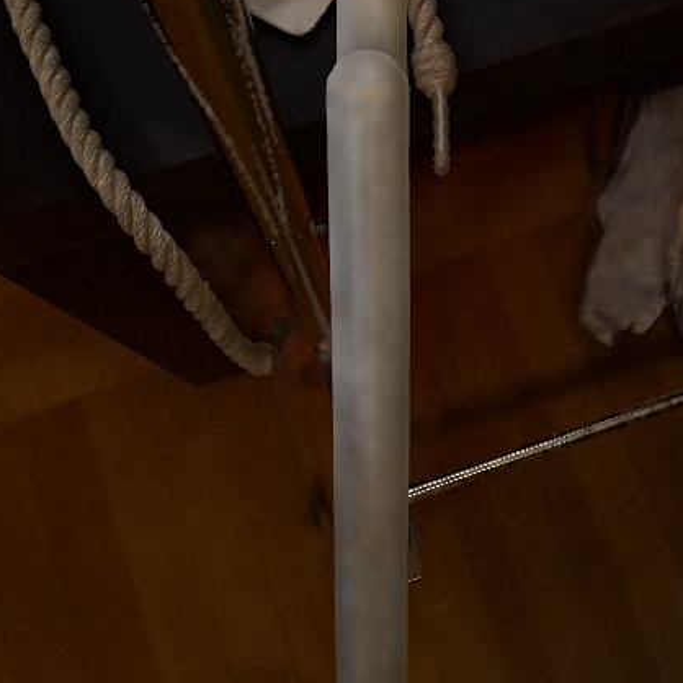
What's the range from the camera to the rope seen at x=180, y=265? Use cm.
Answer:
about 35.0 cm
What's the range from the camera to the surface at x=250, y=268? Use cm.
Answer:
about 81.4 cm
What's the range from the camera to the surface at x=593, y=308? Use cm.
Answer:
about 74.9 cm
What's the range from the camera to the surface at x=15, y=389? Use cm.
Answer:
about 80.8 cm
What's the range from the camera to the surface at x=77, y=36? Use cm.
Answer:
about 36.4 cm
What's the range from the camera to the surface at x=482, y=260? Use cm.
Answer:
about 80.1 cm
